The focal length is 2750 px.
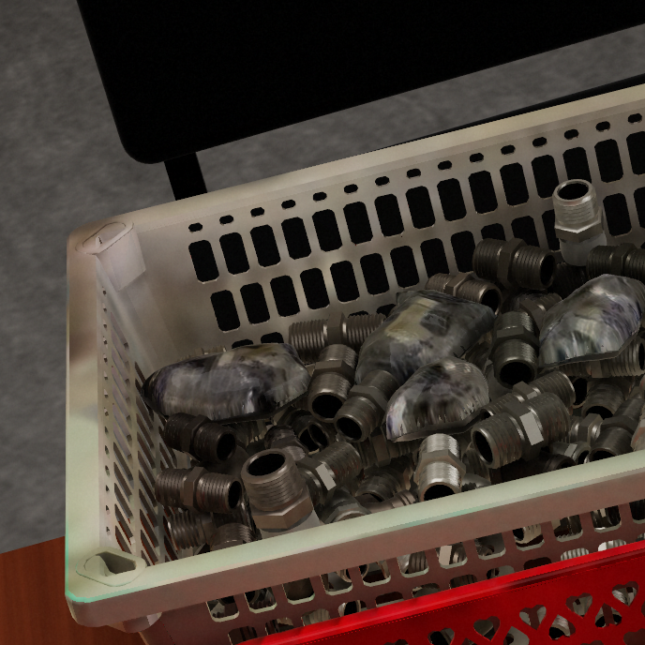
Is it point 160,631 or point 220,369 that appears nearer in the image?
point 160,631

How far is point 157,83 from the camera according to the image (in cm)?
180.1

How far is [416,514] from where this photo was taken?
113.4cm

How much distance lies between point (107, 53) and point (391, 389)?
54.1 cm

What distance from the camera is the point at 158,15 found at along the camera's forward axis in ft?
5.83

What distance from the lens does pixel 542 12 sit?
5.959ft

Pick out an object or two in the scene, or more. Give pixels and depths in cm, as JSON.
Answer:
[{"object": "white basket", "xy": [142, 596], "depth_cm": 113.7}, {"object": "plastic-wrapped package", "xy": [259, 387], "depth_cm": 133.7}]

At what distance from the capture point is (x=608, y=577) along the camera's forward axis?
113.3 cm

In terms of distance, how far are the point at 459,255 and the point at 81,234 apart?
1.150ft

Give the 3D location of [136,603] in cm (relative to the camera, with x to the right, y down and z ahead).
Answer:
(-7.7, 11.7, 113.9)

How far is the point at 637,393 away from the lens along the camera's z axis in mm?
1338

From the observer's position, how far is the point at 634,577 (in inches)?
44.63

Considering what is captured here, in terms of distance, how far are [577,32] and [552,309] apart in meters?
0.53

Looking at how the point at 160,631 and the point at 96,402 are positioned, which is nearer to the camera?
the point at 160,631

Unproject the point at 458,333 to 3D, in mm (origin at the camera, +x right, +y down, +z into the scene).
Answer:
(66, 5, 1341)

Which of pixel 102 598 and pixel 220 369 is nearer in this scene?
pixel 102 598

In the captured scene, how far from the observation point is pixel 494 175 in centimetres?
139.7

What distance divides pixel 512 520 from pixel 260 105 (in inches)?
28.91
